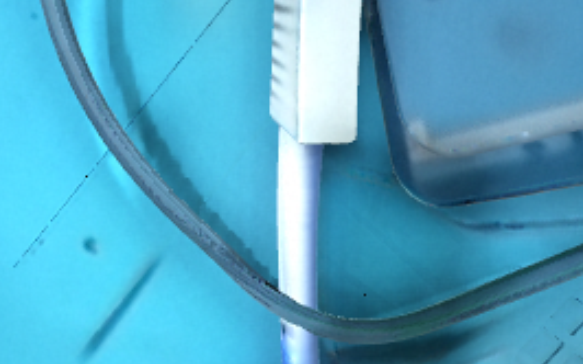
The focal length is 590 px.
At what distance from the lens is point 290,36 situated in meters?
0.090

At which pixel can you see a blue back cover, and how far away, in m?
(492, 178), 0.100 m

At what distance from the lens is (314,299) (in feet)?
0.334

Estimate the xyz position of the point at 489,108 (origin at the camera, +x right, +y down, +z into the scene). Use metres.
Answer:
(0.032, -0.011, 0.098)

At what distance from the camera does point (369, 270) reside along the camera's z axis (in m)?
0.109

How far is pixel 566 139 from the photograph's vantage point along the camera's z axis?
9.8 cm

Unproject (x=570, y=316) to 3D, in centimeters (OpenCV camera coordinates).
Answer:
(5.2, 2.6, 10.9)

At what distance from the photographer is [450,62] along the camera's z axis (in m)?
0.099

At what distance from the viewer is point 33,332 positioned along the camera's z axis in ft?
0.361

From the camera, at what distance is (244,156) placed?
11.0 cm

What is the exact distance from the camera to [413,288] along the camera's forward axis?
0.108 m
